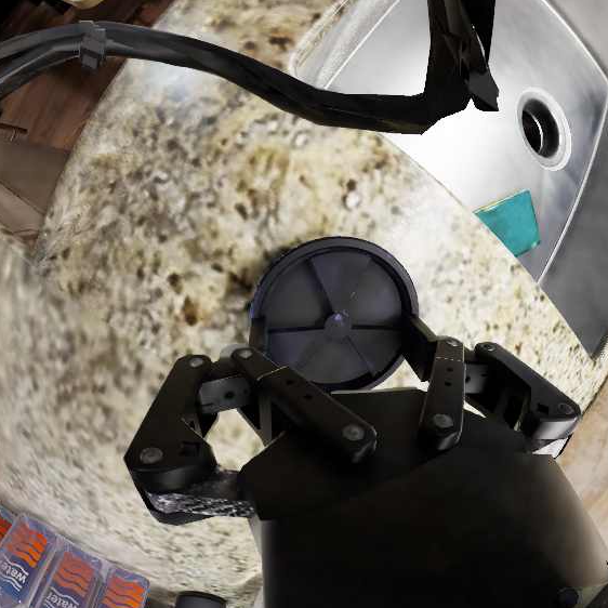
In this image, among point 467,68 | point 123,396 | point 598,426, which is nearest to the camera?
point 467,68

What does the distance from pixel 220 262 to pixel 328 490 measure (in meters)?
0.14

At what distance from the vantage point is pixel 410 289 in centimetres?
15.7

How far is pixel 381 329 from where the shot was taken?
0.16 m

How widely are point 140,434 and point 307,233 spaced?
131 millimetres

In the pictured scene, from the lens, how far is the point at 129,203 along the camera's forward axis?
0.15 meters

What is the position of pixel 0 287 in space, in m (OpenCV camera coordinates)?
(-0.226, -0.010, 0.156)

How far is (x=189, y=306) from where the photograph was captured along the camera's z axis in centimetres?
17.4

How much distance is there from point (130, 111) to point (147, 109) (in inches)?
0.45

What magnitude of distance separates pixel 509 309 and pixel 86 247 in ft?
0.95

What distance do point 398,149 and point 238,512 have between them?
0.602 feet

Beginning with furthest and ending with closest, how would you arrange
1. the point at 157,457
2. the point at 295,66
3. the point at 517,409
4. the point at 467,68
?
1. the point at 295,66
2. the point at 517,409
3. the point at 157,457
4. the point at 467,68

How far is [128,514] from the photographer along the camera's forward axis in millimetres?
226

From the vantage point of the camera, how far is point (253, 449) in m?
0.21

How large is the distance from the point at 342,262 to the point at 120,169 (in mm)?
136

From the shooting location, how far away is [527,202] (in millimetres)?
314

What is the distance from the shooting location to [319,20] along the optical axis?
13.2 centimetres

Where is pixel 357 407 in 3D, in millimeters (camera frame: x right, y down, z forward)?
(17, 32, 92)

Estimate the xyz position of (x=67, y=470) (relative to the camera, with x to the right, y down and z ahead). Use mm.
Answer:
(-219, 160, 206)

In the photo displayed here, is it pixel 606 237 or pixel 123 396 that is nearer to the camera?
pixel 123 396

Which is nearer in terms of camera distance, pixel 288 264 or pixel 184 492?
pixel 184 492

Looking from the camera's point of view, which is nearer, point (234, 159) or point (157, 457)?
point (157, 457)

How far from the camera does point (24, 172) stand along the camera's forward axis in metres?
0.34
